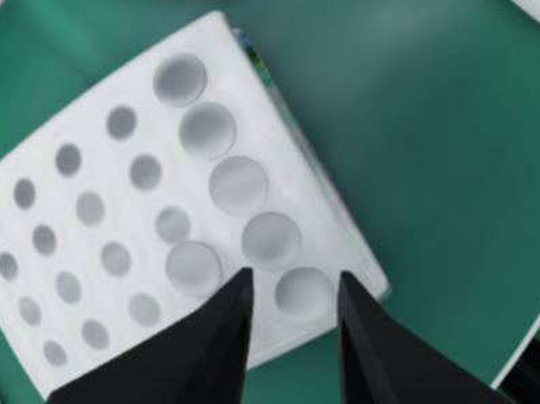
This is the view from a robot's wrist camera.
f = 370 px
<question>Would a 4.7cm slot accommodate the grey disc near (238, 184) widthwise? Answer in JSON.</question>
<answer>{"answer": true}</answer>
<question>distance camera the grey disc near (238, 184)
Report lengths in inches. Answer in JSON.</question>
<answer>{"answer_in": 4.7}</answer>
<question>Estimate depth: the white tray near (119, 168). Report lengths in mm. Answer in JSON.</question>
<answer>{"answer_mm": 122}</answer>
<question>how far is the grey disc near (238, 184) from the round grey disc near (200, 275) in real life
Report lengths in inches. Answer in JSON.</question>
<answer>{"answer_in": 1.3}</answer>
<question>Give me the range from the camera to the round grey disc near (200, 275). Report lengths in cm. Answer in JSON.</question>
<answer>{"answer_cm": 11.8}</answer>
